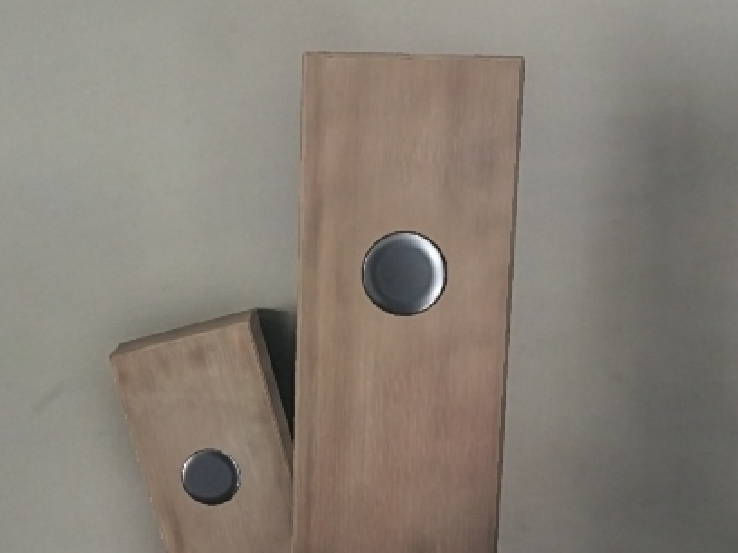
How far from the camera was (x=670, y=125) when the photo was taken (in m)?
0.149

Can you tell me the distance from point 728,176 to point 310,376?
0.220ft

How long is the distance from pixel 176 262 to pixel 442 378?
0.184 ft

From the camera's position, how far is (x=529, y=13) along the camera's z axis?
5.78 inches

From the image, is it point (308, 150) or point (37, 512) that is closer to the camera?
point (308, 150)

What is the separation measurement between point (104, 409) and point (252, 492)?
0.87 inches

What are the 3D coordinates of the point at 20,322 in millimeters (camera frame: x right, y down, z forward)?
(-43, 6, 154)

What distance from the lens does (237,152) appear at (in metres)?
0.150

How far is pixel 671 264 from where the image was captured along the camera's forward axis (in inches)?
5.97

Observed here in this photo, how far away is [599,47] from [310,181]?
5.7cm

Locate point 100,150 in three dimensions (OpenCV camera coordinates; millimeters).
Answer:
(-32, -15, 150)

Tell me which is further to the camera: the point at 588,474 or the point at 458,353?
the point at 588,474

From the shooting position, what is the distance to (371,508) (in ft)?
0.354

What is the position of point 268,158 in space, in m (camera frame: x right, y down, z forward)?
(-0.012, -0.014, 0.150)

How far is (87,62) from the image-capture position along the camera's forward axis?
0.487 feet

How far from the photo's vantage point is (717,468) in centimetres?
15.6

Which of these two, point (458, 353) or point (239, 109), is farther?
point (239, 109)

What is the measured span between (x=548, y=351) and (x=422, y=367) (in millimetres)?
51

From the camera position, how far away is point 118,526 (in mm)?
159

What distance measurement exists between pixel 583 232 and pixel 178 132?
1.95 inches

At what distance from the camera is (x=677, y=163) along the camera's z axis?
15.0 centimetres
